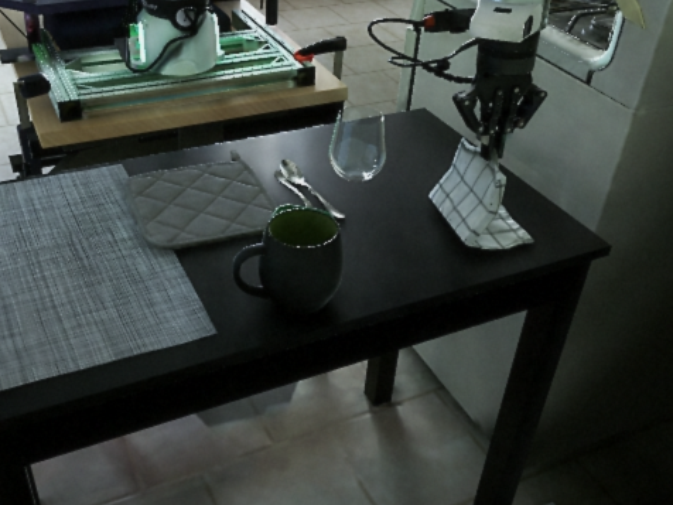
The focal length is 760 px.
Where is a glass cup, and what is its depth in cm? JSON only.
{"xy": [358, 139], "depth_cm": 115.8}
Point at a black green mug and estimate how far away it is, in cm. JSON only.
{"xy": [290, 252], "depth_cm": 88.2}
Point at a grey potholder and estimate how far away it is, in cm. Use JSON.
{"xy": [174, 201], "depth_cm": 113.6}
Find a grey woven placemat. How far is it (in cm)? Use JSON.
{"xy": [19, 262], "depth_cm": 100.9}
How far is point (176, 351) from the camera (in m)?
0.888
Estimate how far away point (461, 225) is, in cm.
108.6
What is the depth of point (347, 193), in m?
1.195
